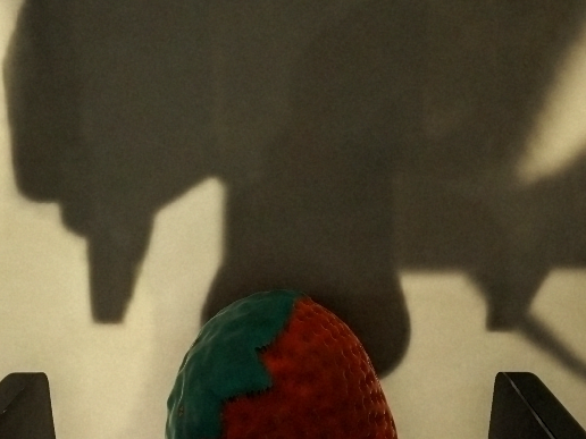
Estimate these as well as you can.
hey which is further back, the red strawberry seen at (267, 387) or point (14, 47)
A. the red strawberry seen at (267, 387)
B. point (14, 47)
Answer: B
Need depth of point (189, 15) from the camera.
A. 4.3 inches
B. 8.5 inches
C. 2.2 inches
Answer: A
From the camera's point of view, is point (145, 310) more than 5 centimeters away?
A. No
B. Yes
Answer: B
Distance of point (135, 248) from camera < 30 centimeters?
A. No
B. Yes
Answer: B
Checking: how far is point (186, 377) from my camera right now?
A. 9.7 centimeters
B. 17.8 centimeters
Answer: A
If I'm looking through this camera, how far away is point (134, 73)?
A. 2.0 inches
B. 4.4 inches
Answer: B
